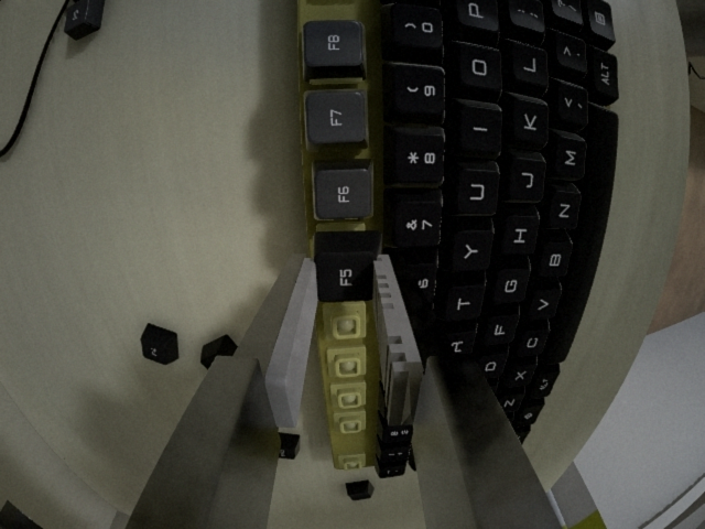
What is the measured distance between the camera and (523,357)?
0.390 feet

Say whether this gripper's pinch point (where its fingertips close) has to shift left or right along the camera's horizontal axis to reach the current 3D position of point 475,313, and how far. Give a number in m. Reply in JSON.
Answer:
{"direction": "right", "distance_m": 0.045}

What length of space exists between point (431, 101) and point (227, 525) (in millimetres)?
92

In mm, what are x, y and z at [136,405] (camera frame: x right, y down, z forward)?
(-147, 95, 157)

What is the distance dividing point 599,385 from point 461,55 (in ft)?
0.748

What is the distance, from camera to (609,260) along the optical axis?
0.121 m

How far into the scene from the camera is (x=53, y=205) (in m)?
0.103

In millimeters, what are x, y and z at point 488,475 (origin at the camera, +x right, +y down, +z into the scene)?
(12, 18, 20)

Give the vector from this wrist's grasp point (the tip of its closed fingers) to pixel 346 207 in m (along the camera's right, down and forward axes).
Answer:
(0.000, -0.018, 0.003)

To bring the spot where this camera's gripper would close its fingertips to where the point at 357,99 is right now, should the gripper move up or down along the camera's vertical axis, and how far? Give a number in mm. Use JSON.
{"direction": "up", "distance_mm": 45}

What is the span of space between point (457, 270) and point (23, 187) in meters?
0.223

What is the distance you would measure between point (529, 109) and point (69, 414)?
1.250 feet

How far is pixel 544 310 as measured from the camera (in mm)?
105

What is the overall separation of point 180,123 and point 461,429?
123 mm

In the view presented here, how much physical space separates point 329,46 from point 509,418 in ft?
0.570

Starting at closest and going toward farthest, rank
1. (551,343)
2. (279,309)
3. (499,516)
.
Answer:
(499,516)
(279,309)
(551,343)

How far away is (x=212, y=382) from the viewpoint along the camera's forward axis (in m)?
0.031

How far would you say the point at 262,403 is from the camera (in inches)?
1.40

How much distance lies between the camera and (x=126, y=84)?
8.6 cm

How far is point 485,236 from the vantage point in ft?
0.296

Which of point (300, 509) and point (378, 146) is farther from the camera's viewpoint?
point (300, 509)

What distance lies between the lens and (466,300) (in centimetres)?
9.9

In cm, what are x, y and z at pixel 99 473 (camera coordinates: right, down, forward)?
(-31.3, 25.9, 22.4)

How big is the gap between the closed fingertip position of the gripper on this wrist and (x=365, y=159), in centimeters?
3.4

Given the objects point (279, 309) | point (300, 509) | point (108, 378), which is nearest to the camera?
point (279, 309)

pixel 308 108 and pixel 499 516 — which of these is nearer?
pixel 499 516

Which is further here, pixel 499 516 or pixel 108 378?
pixel 108 378
